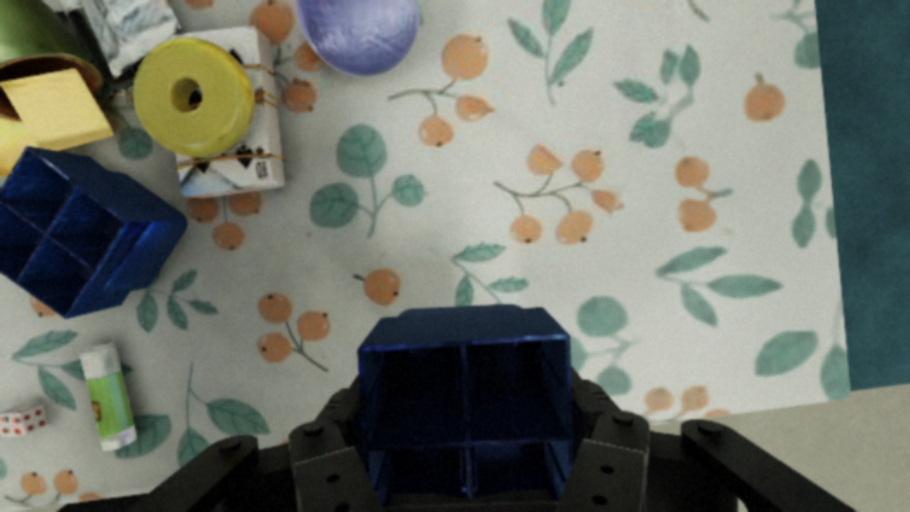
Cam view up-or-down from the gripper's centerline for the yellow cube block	Up
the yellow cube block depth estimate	22.3 centimeters
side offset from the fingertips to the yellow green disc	Left by 15.5 centimeters
